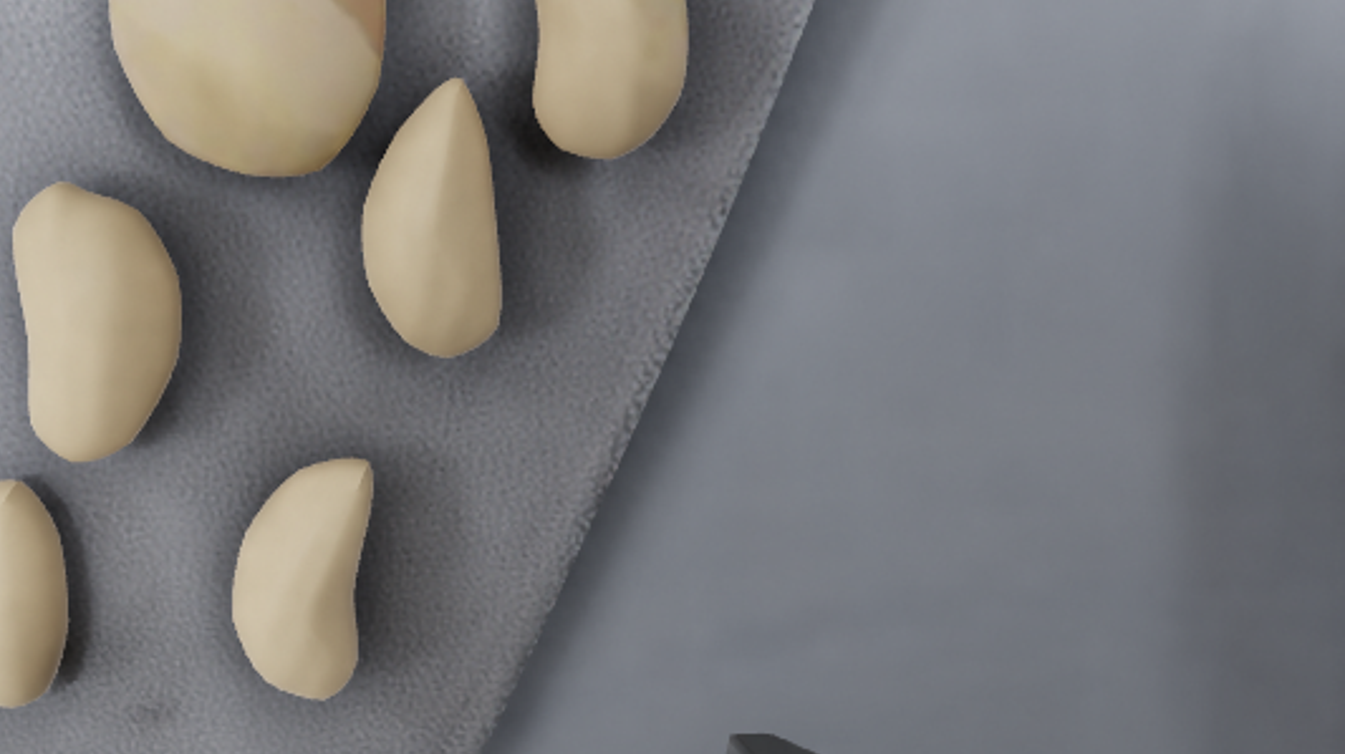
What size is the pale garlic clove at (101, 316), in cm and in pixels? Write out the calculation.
True span ≈ 3.1 cm
Opposite edges: (89, 192), (115, 453)
Span in the image = √((115 - 89)² + (453 - 192)²) = 262 px
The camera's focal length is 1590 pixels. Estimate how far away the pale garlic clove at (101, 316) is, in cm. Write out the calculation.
Depth = focal length × true span / span in the image = 1590 × 3.1 / 262 = 18.8 cm
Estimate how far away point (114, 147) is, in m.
0.188
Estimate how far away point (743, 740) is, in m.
0.085
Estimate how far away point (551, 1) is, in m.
0.170
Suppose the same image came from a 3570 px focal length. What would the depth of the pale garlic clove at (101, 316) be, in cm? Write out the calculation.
Depth = focal length × true span / span in the image = 3570 × 3.1 / 262 = 42.2 cm
